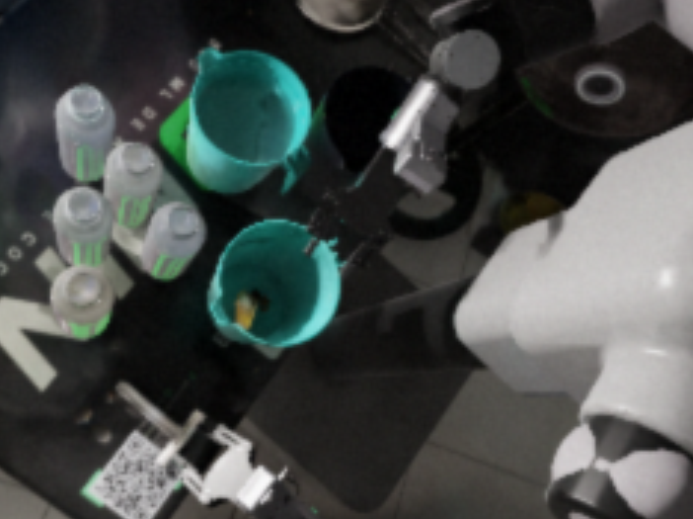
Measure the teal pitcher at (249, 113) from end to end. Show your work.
Real size ≈ 18.3 cm
Endpoints: (246, 189), (253, 51)
Apparent size = √((253 - 246)² + (189 - 51)²) = 138 px
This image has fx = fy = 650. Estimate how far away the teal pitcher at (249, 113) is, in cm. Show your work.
Depth = focal length × real size / apparent size = 650 × 18.3 / 138 = 86.2 cm
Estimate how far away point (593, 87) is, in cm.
106.4
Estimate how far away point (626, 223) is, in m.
0.52
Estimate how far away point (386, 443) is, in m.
1.40
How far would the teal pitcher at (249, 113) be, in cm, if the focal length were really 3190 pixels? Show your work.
Depth = focal length × real size / apparent size = 3190 × 18.3 / 138 = 423.0 cm
